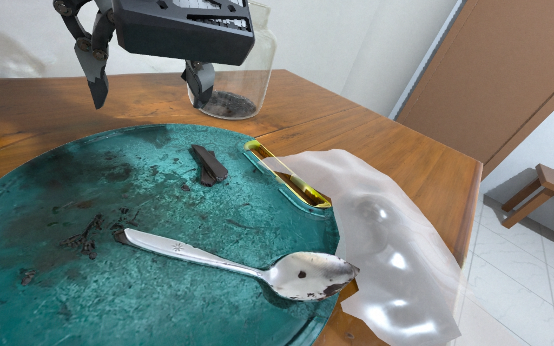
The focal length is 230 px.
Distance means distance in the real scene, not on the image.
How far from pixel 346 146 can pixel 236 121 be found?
20.3cm

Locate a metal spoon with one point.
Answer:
[281, 275]

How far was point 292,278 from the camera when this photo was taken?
17.6 centimetres

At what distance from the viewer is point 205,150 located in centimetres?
28.4

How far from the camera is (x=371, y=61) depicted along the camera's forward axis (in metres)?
1.327

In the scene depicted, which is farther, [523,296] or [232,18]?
[523,296]

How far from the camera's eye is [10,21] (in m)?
0.337

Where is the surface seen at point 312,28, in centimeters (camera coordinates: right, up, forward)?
(12.7, 51.7, 80.8)

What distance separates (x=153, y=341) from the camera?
133 millimetres

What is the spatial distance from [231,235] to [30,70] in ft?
1.550

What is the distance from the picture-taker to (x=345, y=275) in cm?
16.1

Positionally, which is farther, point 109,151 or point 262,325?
point 109,151

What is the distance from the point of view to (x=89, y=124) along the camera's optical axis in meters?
0.293

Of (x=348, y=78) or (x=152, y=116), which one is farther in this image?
(x=348, y=78)

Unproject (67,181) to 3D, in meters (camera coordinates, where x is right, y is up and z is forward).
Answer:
(-0.192, -0.008, 0.208)

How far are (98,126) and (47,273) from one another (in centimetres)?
21.1

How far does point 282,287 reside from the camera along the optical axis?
169 mm

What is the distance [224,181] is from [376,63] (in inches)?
58.64
